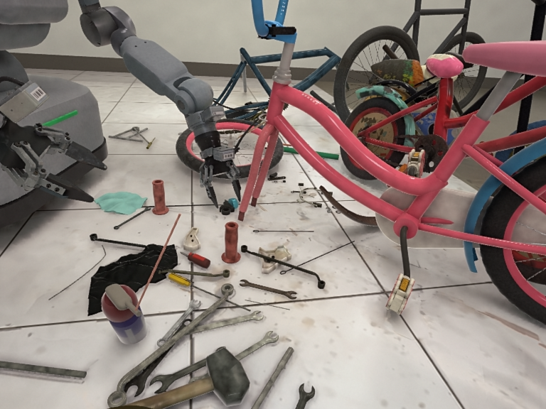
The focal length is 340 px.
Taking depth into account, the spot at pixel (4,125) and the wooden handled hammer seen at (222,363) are 16.8 inches apart.
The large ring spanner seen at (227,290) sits 25.9 inches from the camera.
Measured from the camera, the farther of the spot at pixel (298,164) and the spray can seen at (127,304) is the spot at pixel (298,164).
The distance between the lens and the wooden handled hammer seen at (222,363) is 19.7 inches.
